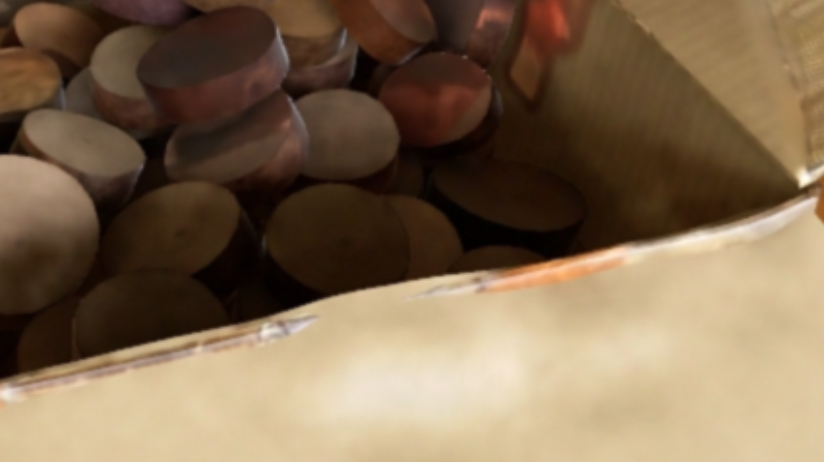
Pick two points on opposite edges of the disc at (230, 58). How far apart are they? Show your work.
Actual size ≈ 6.2 cm
Edge pixels: (145, 94), (280, 38)
Apparent size = √((280 − 145)² + (94 − 38)²) = 146 px
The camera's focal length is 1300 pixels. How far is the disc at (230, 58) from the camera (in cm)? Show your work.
Depth = focal length × actual size / apparent size = 1300 × 6.2 / 146 = 55.2 cm
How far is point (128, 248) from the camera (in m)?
0.510
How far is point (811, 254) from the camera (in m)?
0.435
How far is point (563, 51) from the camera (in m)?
0.579
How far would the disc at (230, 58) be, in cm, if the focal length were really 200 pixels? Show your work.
Depth = focal length × actual size / apparent size = 200 × 6.2 / 146 = 8.5 cm
